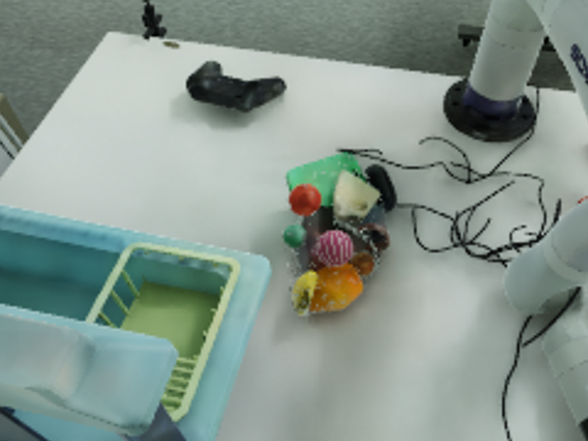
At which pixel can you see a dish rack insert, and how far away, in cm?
[158, 317], 65.4 cm

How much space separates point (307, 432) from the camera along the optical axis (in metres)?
0.622

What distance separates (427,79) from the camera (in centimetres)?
98.2

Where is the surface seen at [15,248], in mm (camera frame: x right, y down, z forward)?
(-336, 33, 702)

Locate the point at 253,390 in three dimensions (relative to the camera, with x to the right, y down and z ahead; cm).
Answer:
(-4.4, 19.8, 65.3)

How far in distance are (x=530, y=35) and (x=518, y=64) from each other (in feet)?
0.170

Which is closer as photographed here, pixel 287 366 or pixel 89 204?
pixel 287 366

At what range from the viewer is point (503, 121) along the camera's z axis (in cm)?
88.3

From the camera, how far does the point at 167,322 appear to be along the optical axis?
64.9 cm

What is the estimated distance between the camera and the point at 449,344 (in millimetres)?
675

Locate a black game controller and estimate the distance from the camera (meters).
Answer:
[211, 79], 0.925 meters

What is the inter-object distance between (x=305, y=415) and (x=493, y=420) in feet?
0.714

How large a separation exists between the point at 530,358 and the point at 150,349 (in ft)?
1.631

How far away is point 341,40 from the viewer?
2363 mm

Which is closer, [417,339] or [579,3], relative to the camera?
[579,3]

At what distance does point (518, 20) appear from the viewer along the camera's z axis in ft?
2.419

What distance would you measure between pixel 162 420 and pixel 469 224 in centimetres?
51.9

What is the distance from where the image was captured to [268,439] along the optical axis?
0.619 meters

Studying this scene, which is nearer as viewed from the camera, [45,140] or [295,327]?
[295,327]
